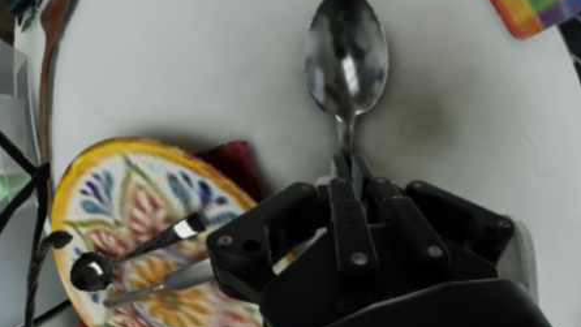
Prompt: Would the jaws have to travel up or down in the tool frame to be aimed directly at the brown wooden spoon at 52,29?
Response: It's up.

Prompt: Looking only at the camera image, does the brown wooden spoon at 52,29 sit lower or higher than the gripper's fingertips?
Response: The brown wooden spoon at 52,29 is higher in the camera image.

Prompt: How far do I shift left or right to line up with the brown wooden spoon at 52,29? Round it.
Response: 34 cm left, approximately.

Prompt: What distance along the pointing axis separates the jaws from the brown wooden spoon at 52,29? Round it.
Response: 9 cm or so.

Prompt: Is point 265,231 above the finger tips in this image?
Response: No.

